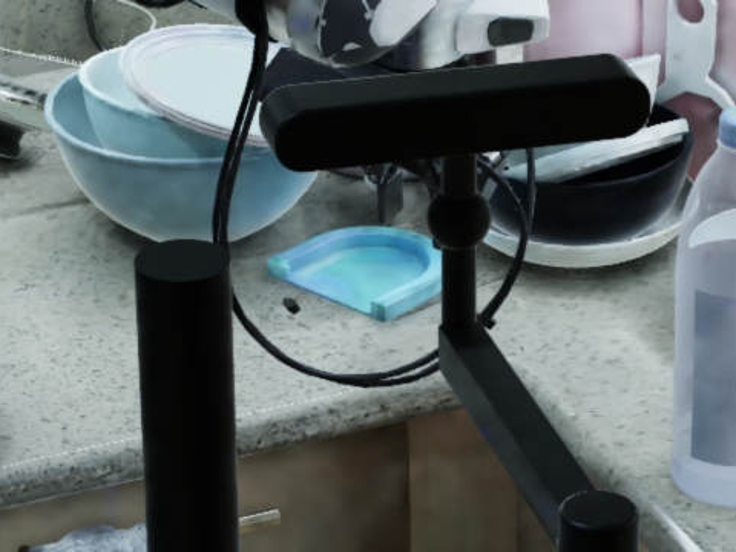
Question: what is distance of the water bottle near (730, 236) to the camera
Answer: 2.18 m

Question: What is the range offset of the spot at (40, 269) behind the spot at (226, 394)?
Answer: 1.26 m

Question: Tell me the distance from the viewpoint to the spot at (411, 105).
Answer: 1.59 m

Question: So how much further back is the spot at (632, 154) than the spot at (147, 414), then?
Answer: 1.30 m

Question: the camera and the spot at (66, 503) more than 2 m apart?
Answer: Yes

